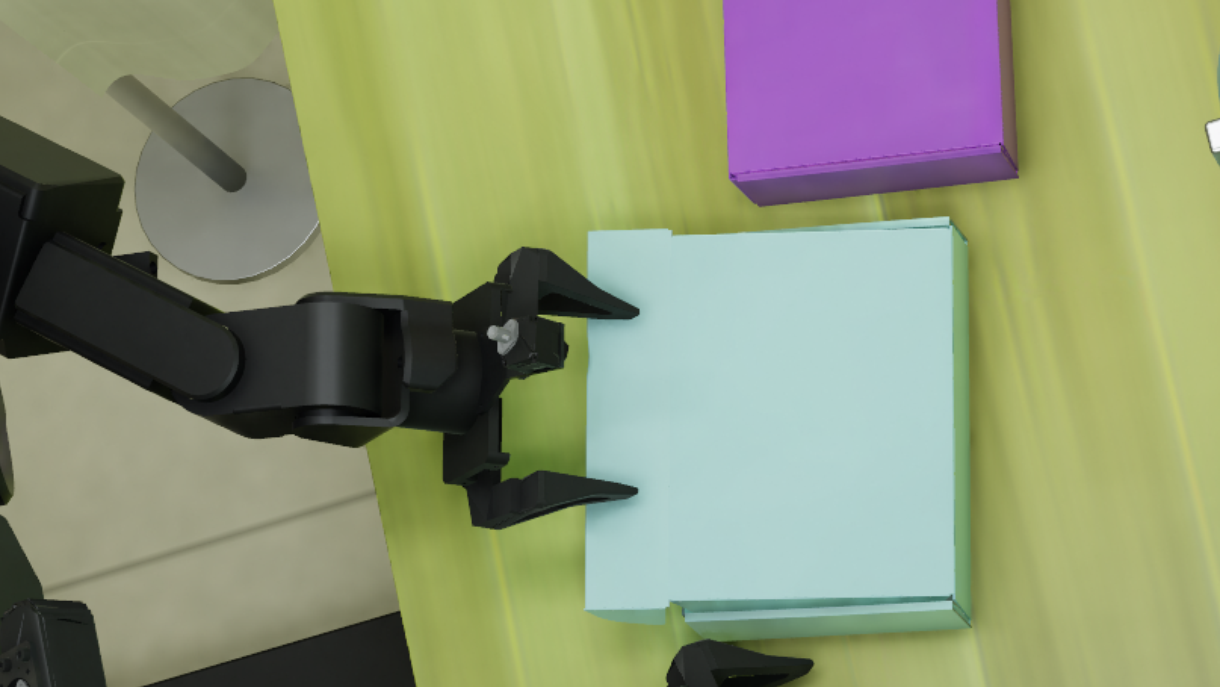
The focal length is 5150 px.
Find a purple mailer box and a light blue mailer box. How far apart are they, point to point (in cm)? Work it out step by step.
Purple mailer box: pixel (856, 32), depth ~ 292.5 cm
Light blue mailer box: pixel (815, 391), depth ~ 286.5 cm
Offset in the image plane ~ 20.5 cm
Depth offset = 292.5 - 286.5 = 6.0 cm
Total distance = sqrt(offset in the image plane**2 + depth offset**2) = sqrt(20.5**2 + 6.0**2) = 21.4 cm
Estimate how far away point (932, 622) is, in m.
2.858
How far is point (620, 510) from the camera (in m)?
2.861
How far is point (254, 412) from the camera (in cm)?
277.9
